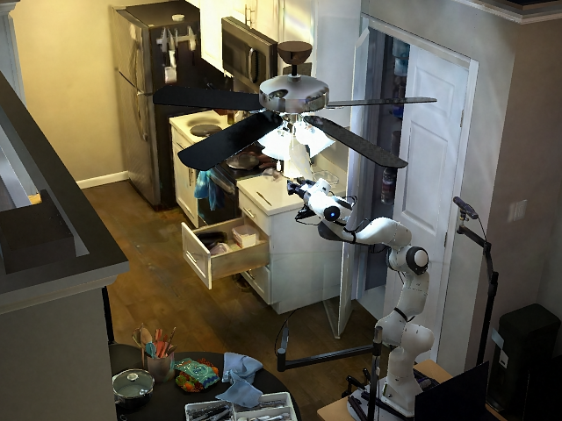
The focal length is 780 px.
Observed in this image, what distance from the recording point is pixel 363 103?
10.819 ft

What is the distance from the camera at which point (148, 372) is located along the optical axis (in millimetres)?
3781

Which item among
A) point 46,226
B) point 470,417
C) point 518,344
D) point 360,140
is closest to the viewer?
point 46,226

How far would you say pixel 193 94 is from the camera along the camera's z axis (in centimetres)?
341.9

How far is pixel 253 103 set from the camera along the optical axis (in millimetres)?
3313

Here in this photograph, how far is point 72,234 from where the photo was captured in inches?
72.18

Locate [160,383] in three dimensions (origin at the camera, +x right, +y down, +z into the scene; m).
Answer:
(-0.599, 0.860, 3.845)

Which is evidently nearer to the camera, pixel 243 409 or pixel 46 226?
pixel 46 226

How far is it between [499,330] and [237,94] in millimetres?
2248

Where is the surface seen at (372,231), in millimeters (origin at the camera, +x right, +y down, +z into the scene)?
(390, 88, 3314)

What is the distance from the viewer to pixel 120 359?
4.407m

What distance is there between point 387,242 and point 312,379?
190.1 cm

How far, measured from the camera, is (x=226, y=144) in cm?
296.6

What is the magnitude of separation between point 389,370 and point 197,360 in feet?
3.528

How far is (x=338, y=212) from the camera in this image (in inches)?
124.46

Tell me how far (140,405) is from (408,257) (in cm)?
146.0

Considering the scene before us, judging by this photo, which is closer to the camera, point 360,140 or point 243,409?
point 360,140
